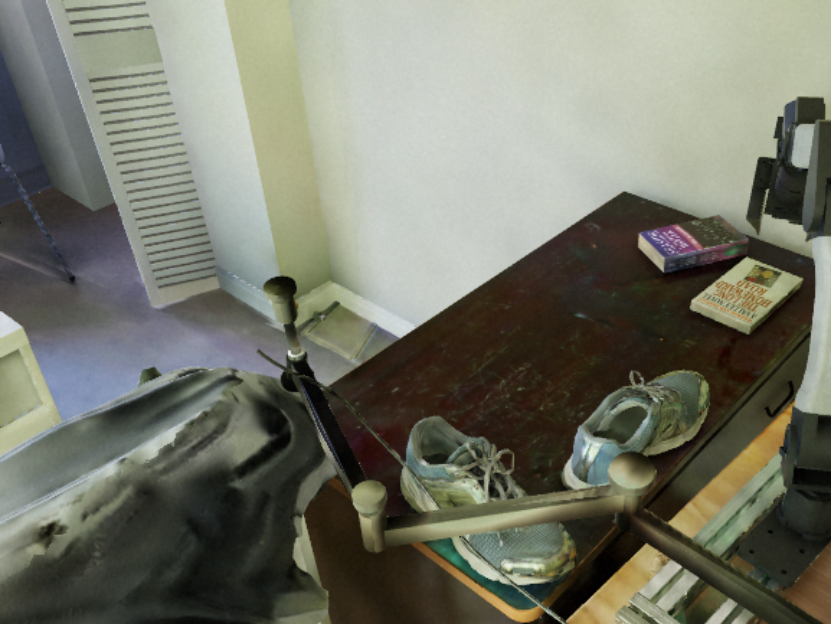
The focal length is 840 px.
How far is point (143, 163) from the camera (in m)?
2.563
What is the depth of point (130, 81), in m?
2.425
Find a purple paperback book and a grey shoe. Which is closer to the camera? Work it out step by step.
Purple paperback book: pixel (673, 241), depth ~ 150.2 cm
Grey shoe: pixel (677, 411), depth ~ 110.9 cm
Depths: 110.9 < 150.2
Answer: grey shoe
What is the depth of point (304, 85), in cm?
234.7
